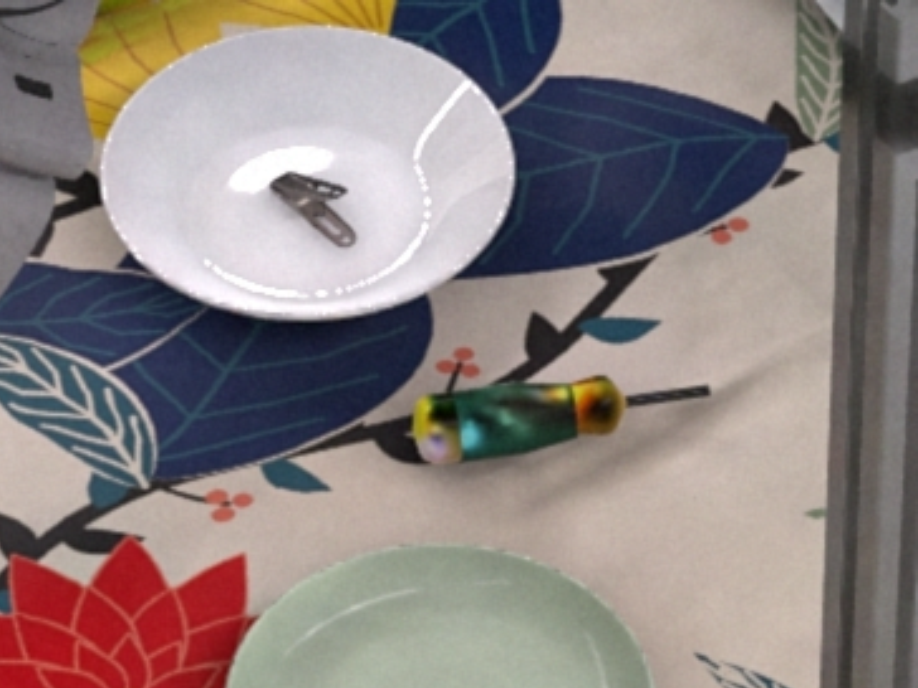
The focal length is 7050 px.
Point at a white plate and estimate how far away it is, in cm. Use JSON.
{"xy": [258, 124], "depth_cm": 351.0}
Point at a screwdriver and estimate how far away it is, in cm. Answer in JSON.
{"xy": [450, 432], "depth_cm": 333.8}
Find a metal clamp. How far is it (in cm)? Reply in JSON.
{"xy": [298, 195], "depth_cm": 345.7}
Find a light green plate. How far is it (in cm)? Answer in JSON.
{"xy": [417, 648], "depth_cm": 327.8}
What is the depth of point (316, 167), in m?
3.492
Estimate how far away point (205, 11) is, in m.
3.577
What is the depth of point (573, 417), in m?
3.343
